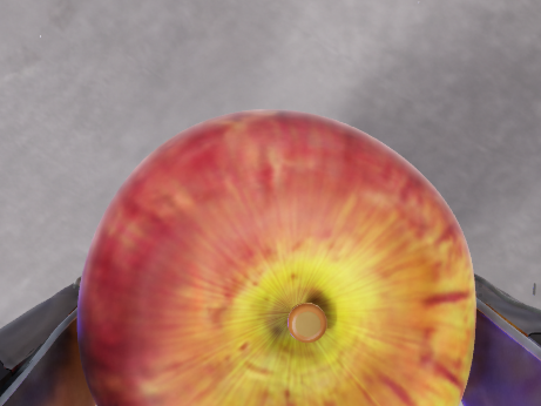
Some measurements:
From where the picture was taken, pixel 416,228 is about 10.6 cm away.
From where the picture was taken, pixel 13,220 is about 24.3 cm away.
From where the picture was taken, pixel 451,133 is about 24.5 cm away.
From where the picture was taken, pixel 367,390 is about 10.5 cm away.
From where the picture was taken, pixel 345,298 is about 11.0 cm away.
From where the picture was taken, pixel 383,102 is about 24.4 cm away.
